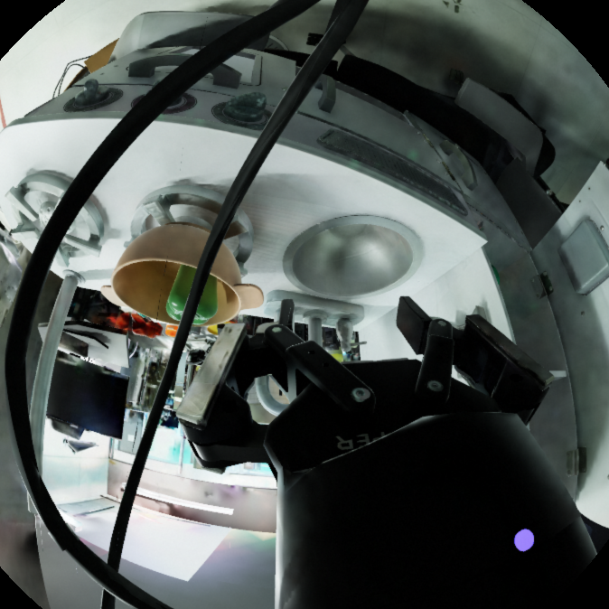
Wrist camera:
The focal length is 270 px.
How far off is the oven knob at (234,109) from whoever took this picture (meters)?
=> Roughly 0.17 m
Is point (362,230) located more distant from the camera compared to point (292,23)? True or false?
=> False
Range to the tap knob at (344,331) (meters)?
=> Roughly 0.40 m
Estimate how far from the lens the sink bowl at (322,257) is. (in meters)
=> Roughly 0.37 m
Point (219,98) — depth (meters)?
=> Roughly 0.19 m
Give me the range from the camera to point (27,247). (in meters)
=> Roughly 0.22 m
